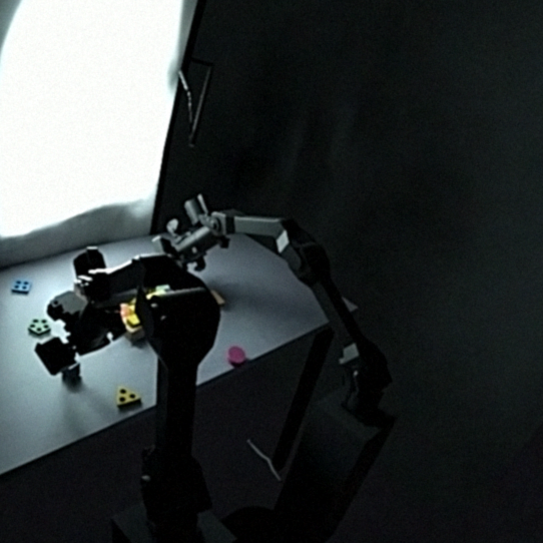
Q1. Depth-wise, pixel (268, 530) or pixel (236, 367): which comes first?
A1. Pixel (236, 367).

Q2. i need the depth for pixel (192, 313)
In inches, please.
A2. 20.3 inches.

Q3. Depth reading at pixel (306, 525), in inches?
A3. 44.3 inches.

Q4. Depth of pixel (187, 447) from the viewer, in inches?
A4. 23.8 inches.

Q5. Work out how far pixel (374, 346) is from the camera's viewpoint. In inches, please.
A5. 39.1 inches.

